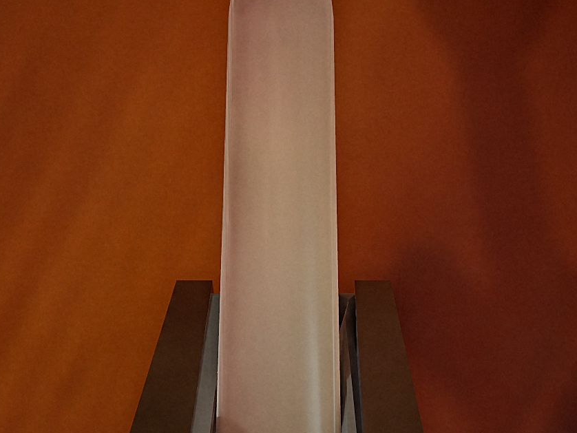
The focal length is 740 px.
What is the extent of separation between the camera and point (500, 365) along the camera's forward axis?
146mm

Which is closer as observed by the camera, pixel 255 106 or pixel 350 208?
pixel 255 106

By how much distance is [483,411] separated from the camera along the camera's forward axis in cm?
14.7

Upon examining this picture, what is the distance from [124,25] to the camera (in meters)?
0.132

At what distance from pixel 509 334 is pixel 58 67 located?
0.100 m

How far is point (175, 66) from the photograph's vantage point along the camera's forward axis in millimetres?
134

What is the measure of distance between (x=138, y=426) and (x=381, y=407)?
0.025 meters

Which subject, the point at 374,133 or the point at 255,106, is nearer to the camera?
the point at 255,106

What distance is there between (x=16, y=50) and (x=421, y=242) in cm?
8.2

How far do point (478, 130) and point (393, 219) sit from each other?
2.4cm

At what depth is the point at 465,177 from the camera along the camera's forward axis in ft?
0.462

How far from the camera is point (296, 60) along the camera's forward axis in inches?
3.39

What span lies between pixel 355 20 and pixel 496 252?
0.052m

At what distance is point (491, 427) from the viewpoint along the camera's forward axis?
0.148 meters

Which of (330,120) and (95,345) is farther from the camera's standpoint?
(95,345)

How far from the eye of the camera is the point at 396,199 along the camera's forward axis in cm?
14.0

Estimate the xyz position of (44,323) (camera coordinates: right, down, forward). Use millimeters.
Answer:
(-45, 20, 138)

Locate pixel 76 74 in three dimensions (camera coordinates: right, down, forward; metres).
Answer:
(-0.038, -0.026, 0.133)

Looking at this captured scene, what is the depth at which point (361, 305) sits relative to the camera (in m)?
0.087

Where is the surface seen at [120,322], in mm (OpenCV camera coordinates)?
(-31, 20, 139)
